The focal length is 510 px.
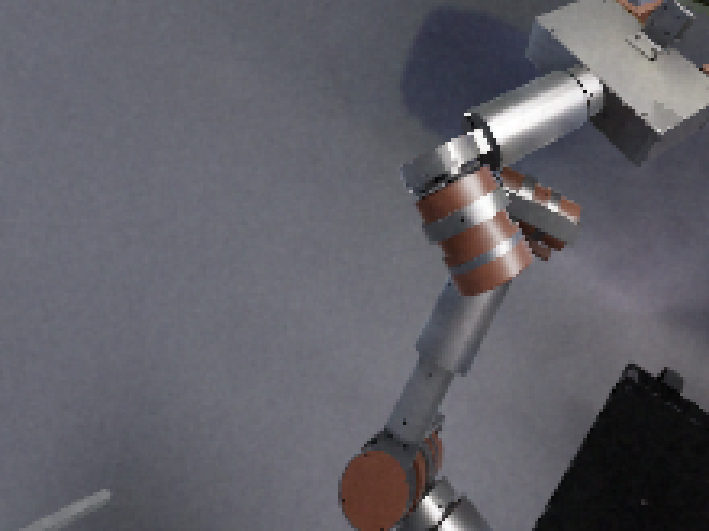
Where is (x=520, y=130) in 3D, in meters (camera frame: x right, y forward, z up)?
(0.118, 0.324, 0.096)

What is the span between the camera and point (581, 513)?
1043mm

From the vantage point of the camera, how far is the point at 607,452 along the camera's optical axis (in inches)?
39.26

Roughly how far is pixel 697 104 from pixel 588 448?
867 millimetres

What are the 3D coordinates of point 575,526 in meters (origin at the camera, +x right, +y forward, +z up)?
(0.453, 1.053, -0.475)

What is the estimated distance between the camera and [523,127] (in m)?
0.324

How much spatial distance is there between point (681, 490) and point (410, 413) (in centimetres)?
64.8

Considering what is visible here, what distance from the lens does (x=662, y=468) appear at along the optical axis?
0.940 meters

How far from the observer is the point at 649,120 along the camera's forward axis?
0.312 metres

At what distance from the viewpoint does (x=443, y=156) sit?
31.4 cm

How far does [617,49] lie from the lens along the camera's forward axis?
34.2cm

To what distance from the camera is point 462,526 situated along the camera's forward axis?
66.0cm

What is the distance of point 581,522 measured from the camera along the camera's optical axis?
104.5 cm

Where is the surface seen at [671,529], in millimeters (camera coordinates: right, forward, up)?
(594, 946, -458)

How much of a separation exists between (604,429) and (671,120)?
33.04 inches

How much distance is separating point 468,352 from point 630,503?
632 millimetres
